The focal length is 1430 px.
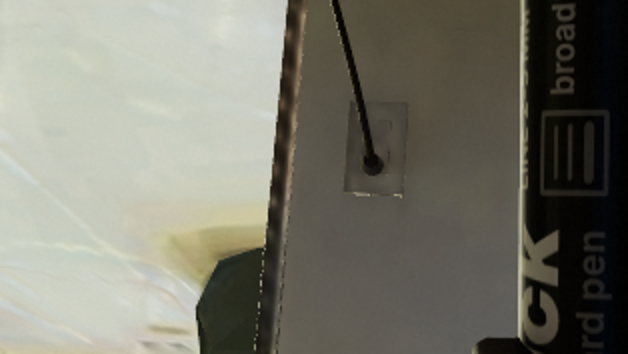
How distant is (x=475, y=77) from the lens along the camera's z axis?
1721mm

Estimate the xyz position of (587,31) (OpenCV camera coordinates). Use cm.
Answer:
(3.0, -1.6, 15.7)

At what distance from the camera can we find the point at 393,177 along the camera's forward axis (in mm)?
1695

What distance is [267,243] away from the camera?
5.554 feet

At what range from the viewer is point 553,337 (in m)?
0.158

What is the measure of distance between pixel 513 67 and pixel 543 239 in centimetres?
158.0

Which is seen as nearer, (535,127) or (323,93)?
(535,127)

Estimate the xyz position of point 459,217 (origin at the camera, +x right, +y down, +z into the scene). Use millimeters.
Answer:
(170, 47, 1677)

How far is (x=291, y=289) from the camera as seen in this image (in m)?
1.677

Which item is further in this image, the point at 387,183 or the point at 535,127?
the point at 387,183

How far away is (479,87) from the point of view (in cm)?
171.7

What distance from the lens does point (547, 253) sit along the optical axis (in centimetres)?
15.9

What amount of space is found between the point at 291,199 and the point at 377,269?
134mm

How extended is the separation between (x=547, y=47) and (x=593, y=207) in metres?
0.019

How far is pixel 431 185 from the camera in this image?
169.2cm
